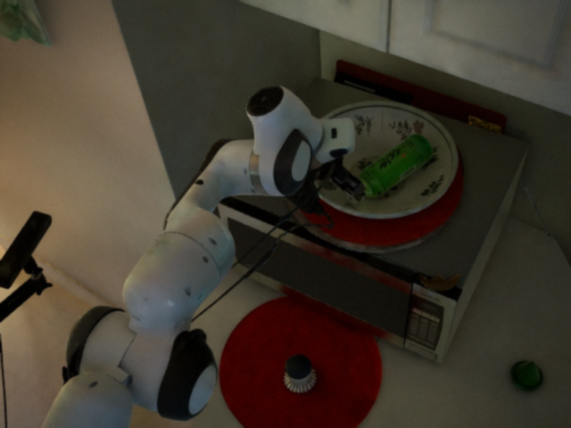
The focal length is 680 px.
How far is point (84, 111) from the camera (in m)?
1.403
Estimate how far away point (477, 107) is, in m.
1.555
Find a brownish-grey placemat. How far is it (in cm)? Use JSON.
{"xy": [374, 247], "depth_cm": 136.5}
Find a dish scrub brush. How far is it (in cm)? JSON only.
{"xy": [300, 381], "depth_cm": 148.7}
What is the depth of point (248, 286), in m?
1.701
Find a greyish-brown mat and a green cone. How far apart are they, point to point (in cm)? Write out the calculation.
Greyish-brown mat: at (417, 242), depth ≈ 136.9 cm
Green cone: at (532, 374), depth ≈ 145.9 cm
Difference in the image plane ≈ 39.0 cm
Depth difference = 145.9 - 136.9 = 9.0 cm
Straight-line distance = √(difference in the image plane² + depth difference²) = √(39.0² + 9.0²) = 40.0 cm
